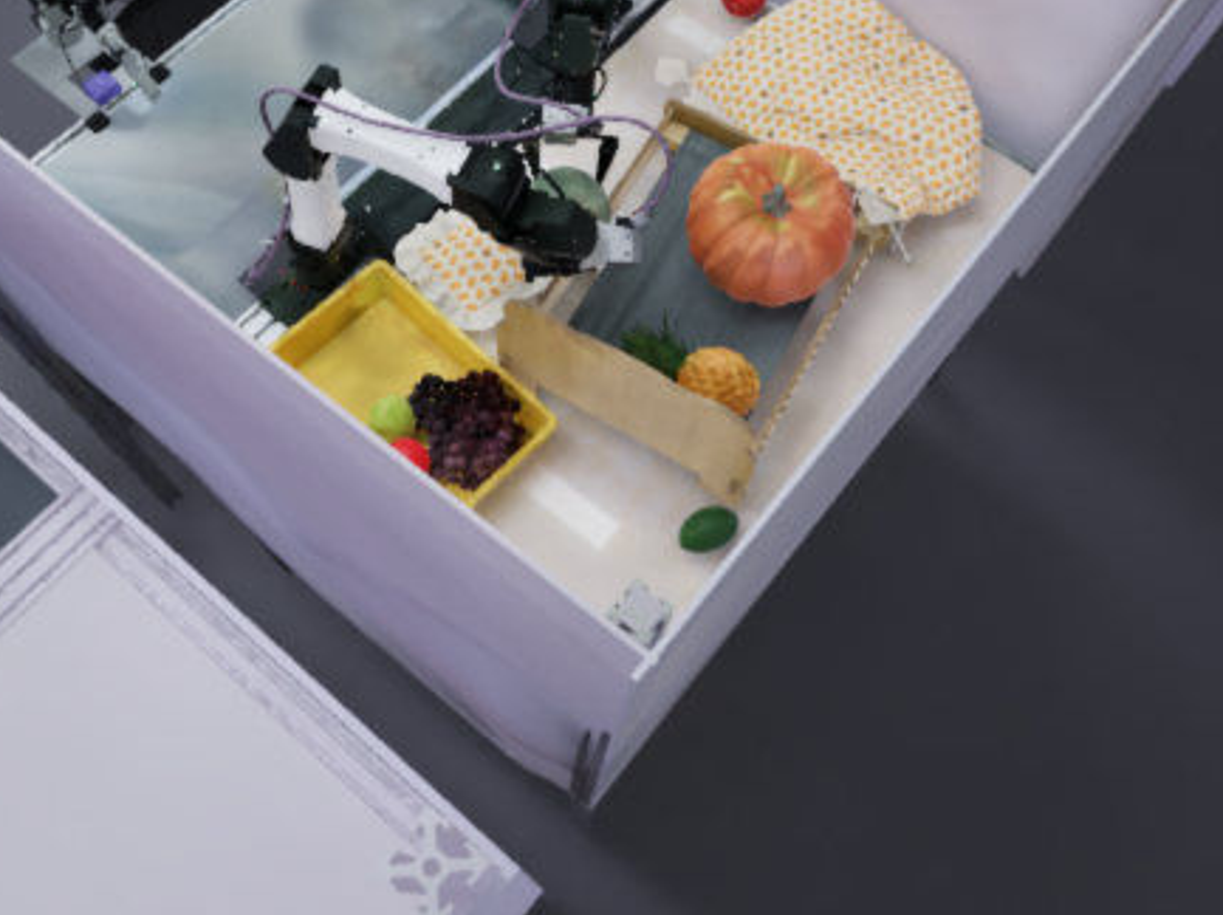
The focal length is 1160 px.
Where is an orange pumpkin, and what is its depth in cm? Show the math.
Pixel: (755, 213)
Edge pixels: (686, 223), (855, 223)
Size in pixels = 855 - 686 = 169 px
True size: about 23.0 cm
Distance from the camera = focal length * true size / size in pixels = 1160 * 23.0 / 169 = 157.9 cm
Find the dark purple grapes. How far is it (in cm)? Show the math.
Pixel: (484, 439)
Edge pixels: (426, 439), (519, 411)
Size in pixels = sqrt((519 - 426)^2 + (439 - 411)^2) = 97 px
True size: about 13.6 cm
Distance from the camera = focal length * true size / size in pixels = 1160 * 13.6 / 97 = 162.6 cm
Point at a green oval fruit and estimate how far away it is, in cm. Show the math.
Pixel: (704, 537)
Edge pixels: (680, 529), (740, 529)
Size in pixels = 740 - 680 = 60 px
True size: about 8.0 cm
Distance from the camera = focal length * true size / size in pixels = 1160 * 8.0 / 60 = 154.7 cm
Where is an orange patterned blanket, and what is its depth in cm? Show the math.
Pixel: (789, 57)
Edge pixels: (748, 28), (976, 196)
Size in pixels = sqrt((976 - 748)^2 + (196 - 28)^2) = 283 px
True size: about 45.9 cm
Distance from the camera = focal length * true size / size in pixels = 1160 * 45.9 / 283 = 188.1 cm
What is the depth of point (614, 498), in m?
1.620
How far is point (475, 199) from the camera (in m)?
1.294
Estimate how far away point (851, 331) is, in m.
1.735
